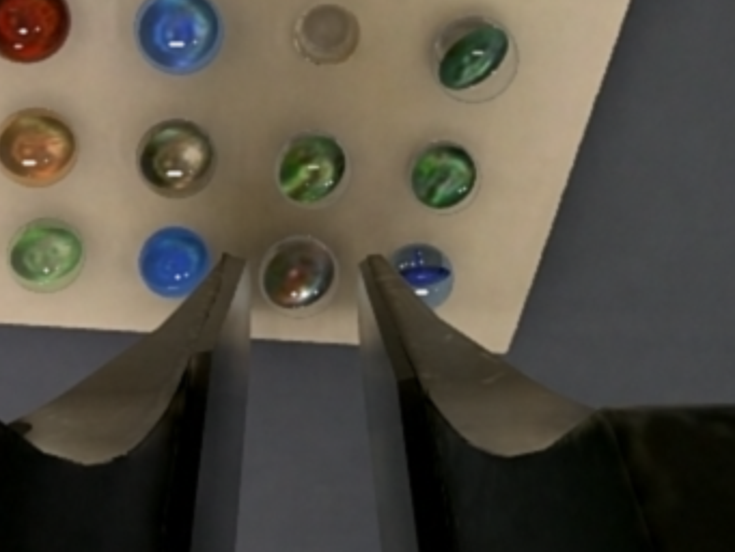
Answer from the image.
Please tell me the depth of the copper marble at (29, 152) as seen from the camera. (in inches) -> roughly 4.9 inches
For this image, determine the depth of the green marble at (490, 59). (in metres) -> roughly 0.119 metres
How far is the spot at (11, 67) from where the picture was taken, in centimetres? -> roughly 12.4 centimetres
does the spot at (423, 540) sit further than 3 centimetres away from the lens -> yes
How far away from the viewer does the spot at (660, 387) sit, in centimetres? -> roughly 20.4 centimetres
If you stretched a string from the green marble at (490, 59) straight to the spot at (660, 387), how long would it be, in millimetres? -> roughly 117 millimetres
